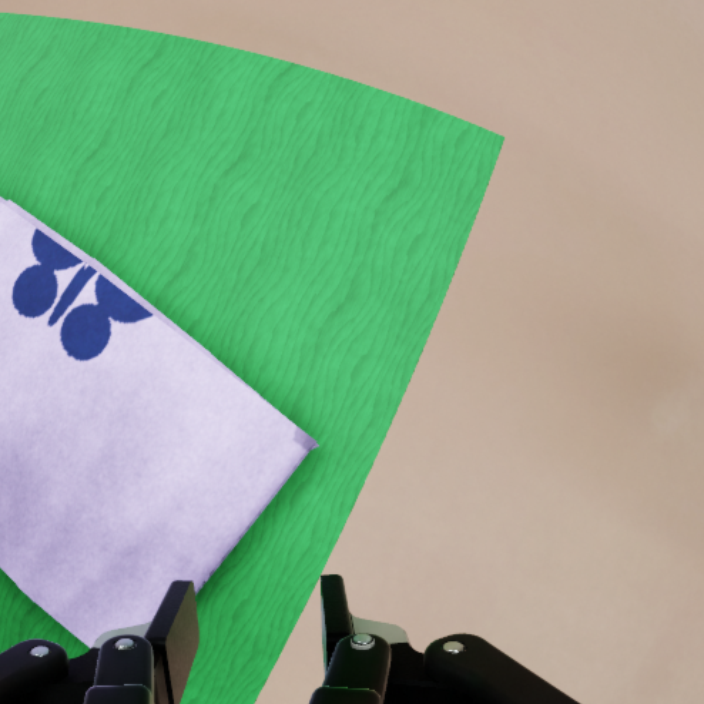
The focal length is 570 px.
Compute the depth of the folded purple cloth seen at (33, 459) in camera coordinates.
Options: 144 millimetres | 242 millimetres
242 millimetres
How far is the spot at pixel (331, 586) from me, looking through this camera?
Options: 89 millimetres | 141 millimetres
141 millimetres
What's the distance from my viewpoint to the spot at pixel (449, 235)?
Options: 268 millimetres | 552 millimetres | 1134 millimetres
268 millimetres
